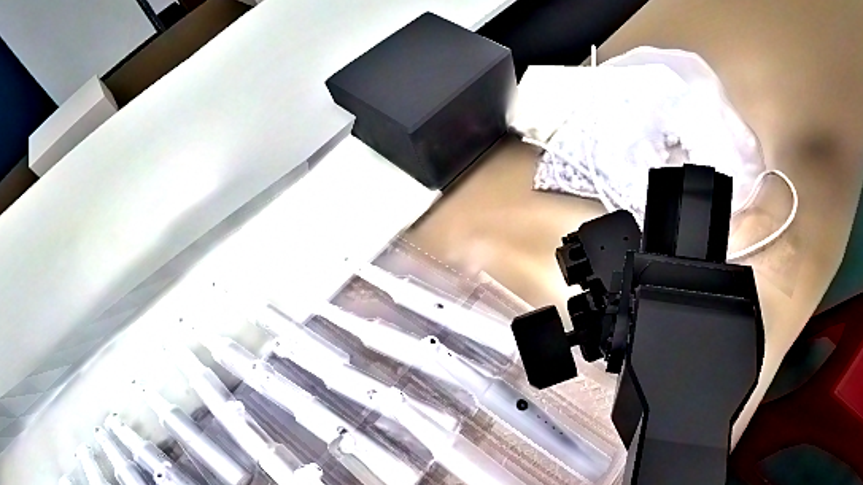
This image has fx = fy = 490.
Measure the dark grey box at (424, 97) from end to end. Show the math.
Physical span ≈ 20.7 cm
Endpoints: (370, 146), (489, 39)
Span in the image = √((489 - 370)² + (146 - 39)²) = 160 px
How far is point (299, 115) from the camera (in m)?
0.662
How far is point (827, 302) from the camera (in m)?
0.977
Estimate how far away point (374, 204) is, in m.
0.607
